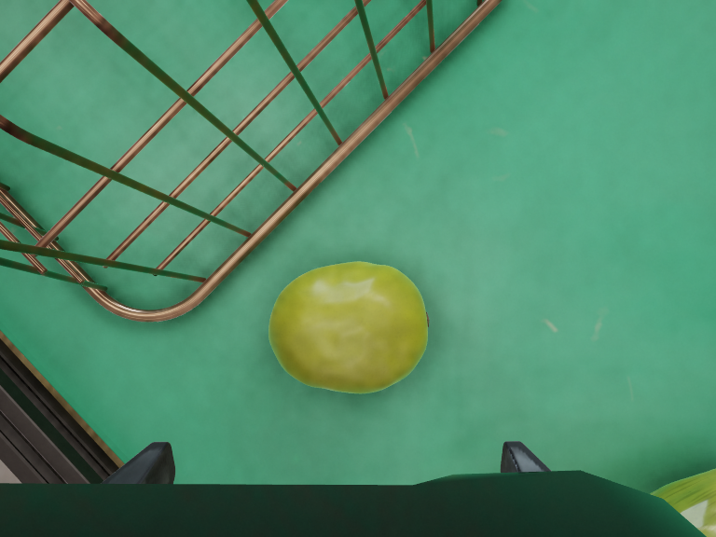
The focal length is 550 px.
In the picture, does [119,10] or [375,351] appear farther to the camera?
[119,10]

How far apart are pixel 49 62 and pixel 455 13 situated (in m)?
0.16

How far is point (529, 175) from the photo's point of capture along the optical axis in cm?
21.2

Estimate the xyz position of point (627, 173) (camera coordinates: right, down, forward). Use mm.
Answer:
(104, -36, 210)

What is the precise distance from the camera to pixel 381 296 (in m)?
0.17

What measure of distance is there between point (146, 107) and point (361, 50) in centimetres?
8.8

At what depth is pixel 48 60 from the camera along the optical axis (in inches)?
8.82

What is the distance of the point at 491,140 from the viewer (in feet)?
0.70

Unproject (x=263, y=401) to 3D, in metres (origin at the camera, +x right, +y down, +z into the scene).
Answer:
(-0.037, 0.053, 0.219)

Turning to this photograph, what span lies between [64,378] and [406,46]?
0.622 ft

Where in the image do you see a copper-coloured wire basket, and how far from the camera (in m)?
[35,34], 0.097 m

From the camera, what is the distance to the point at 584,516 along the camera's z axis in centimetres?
1.9

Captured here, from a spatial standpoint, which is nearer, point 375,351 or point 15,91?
point 375,351

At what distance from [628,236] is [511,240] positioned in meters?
0.04

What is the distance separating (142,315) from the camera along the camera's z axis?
0.22 meters

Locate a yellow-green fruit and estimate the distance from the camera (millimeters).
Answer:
(385,341), 174 millimeters

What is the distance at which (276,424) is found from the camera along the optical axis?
0.719 feet

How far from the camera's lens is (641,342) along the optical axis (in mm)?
210
